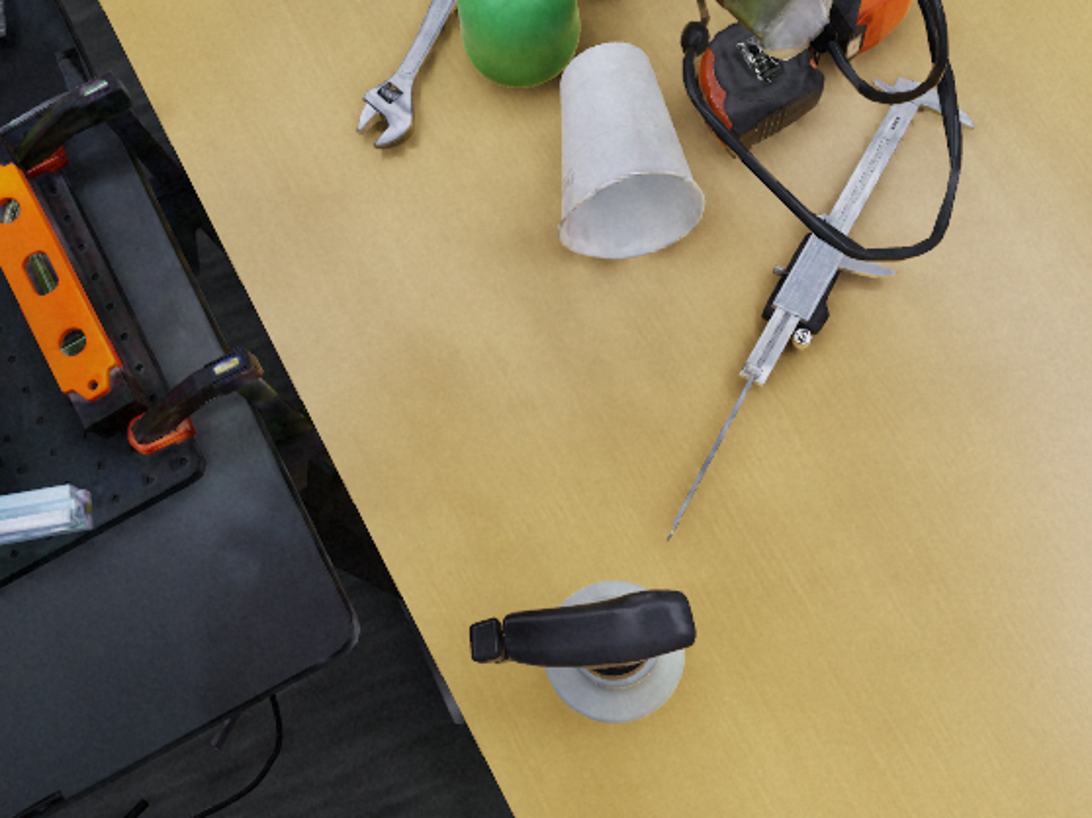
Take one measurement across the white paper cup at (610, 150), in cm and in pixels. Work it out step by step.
Real size ~ 7.4 cm
Edge pixels: (561, 150), (682, 150)
Size in pixels = 682 - 561 = 121 px
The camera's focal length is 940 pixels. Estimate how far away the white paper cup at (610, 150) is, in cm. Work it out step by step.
Depth = focal length * real size / size in pixels = 940 * 7.4 / 121 = 57.5 cm
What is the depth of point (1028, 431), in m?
0.576
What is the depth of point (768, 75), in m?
0.597
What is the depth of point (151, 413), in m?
0.604
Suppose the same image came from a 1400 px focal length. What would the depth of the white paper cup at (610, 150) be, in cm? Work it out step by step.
Depth = focal length * real size / size in pixels = 1400 * 7.4 / 121 = 85.6 cm
